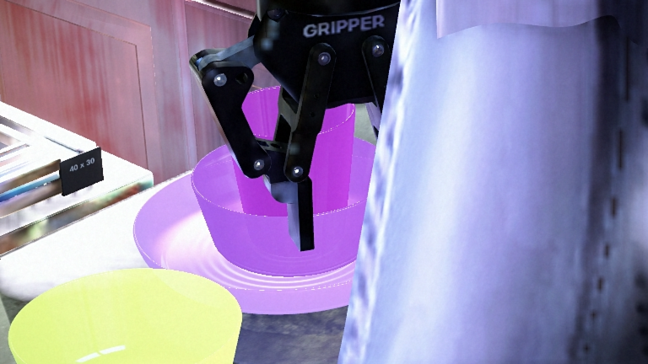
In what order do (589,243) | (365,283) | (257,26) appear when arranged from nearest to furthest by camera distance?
(365,283) → (589,243) → (257,26)

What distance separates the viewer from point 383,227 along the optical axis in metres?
0.608

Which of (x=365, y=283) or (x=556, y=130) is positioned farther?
(x=556, y=130)

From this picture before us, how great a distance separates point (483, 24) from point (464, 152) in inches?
1.90

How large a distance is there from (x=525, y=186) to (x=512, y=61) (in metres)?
0.058

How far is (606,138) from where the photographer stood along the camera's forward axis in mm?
680

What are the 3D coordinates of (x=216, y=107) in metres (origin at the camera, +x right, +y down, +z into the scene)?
(-0.048, -0.034, 0.869)

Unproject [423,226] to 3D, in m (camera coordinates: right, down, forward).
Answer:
(0.033, 0.015, 0.632)

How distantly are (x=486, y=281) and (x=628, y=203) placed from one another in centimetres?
5.7

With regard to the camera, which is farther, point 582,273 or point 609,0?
point 582,273

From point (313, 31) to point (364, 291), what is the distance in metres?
0.270

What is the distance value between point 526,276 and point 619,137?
0.066m

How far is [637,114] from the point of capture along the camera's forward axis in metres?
0.657

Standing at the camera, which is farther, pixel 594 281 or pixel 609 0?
pixel 594 281

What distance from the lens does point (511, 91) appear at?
639mm

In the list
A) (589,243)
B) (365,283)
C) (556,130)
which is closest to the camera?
(365,283)

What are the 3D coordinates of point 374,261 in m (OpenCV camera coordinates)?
(0.016, 0.025, 0.614)

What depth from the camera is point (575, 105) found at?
666 millimetres

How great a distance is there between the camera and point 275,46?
86.8 centimetres

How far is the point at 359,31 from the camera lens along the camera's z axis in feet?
2.878

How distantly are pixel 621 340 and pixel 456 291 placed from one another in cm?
8.5

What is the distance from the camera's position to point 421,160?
60.9cm

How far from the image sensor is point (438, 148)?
0.616m
